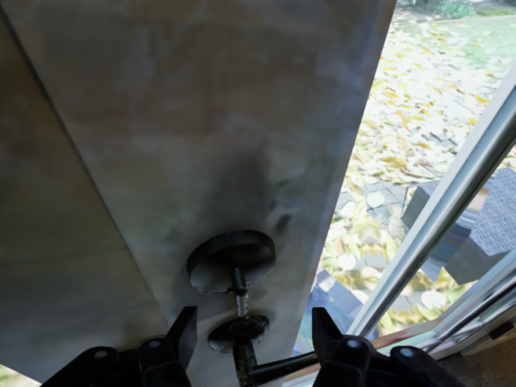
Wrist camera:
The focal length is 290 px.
The distance from the gripper fingertips to the surface at 137,286 is what?

Looks like 9.1cm.

Please find the distance between the surface at 280,372 and the gripper's fingertips.

Roughly 15.2cm.

Please state the horizontal and vertical adjustment that aligns the gripper's axis with the surface at 78,344.

You'd go 14.4cm to the left and 5.3cm down.

From the tips of the fingers, how far forward along the approach axis is the surface at 78,344?

About 6.7cm, forward only.

